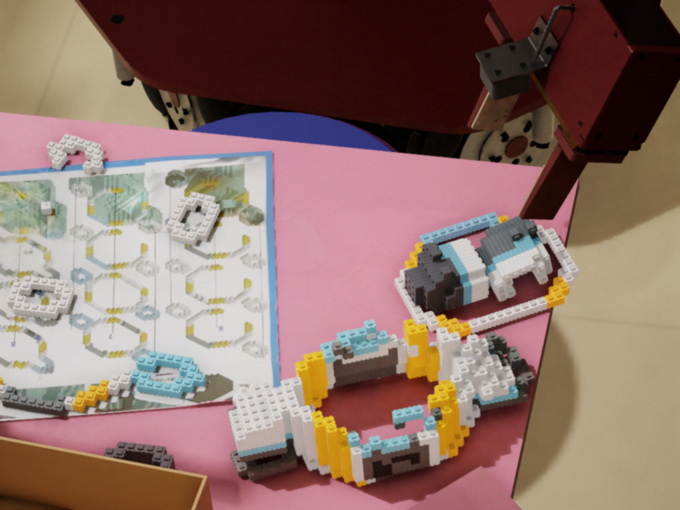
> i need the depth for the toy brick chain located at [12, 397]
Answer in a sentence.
I'd say 1.4 m.
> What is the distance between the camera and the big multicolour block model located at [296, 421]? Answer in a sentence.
The camera is 1.4 m from the big multicolour block model located at [296, 421].
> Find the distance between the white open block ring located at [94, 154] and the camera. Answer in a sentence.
I'd estimate 1.6 m.
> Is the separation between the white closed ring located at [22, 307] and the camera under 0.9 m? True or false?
false
